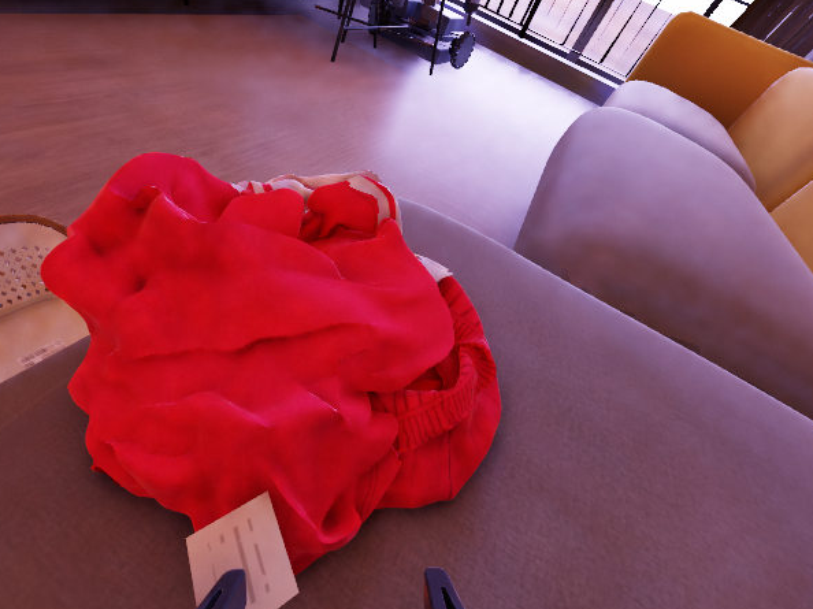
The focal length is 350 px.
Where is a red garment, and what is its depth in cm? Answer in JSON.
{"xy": [277, 470], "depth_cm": 12.8}
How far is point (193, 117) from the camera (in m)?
1.042
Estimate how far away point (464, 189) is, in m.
1.241
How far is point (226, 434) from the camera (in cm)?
12.2
